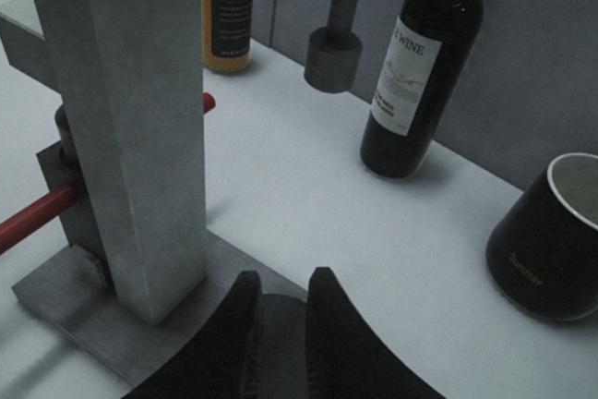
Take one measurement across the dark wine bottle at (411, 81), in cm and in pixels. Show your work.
Real size: about 6.0 cm
Edge pixels: (381, 72), (452, 94)
Size in pixels = sqrt((452 - 381)^2 + (94 - 72)^2) = 74 px
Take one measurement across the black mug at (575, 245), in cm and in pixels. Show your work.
Real size: about 12.1 cm
Edge pixels: (575, 153), (575, 319)
Size in pixels = 319 - 153 = 166 px
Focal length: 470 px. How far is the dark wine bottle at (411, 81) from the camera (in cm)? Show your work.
Distance from the camera = focal length * real size / size in pixels = 470 * 6.0 / 74 = 38.1 cm
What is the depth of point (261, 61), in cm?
53.9
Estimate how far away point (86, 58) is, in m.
0.159
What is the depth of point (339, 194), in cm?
41.2
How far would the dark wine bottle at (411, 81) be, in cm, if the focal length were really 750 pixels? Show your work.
Distance from the camera = focal length * real size / size in pixels = 750 * 6.0 / 74 = 60.8 cm
